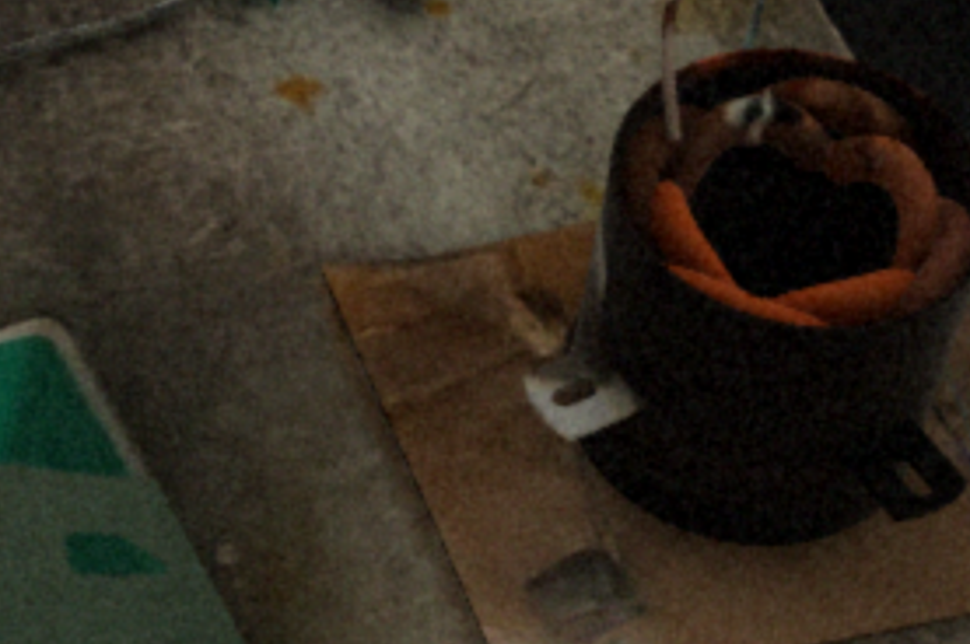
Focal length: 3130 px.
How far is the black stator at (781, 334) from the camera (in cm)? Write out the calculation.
True size: about 16.7 cm
Opposite edges: (704, 536), (882, 70)
Size in pixels = sqrt((882 - 704)^2 + (536 - 70)^2) = 499 px
Distance from the camera = focal length * true size / size in pixels = 3130 * 16.7 / 499 = 104.8 cm
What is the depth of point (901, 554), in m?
1.052
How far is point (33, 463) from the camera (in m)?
1.056
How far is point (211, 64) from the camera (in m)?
1.206
